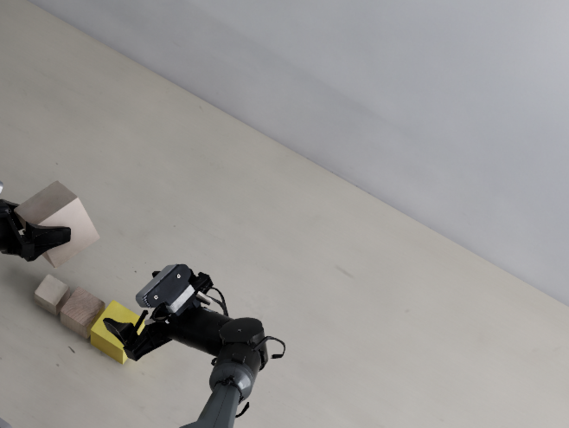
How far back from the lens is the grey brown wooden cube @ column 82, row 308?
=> 252 cm
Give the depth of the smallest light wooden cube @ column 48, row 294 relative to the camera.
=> 253 cm
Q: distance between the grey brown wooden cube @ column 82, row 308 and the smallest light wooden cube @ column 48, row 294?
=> 6 cm
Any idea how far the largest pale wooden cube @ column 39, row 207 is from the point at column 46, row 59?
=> 40 cm
